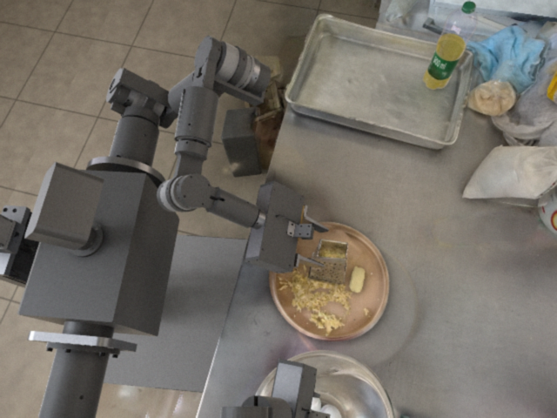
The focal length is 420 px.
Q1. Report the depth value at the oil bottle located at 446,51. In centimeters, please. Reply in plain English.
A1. That's 105.9 centimetres.

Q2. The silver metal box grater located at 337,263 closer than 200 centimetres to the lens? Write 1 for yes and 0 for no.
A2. 1

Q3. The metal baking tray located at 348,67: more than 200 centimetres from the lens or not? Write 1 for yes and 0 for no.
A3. 0

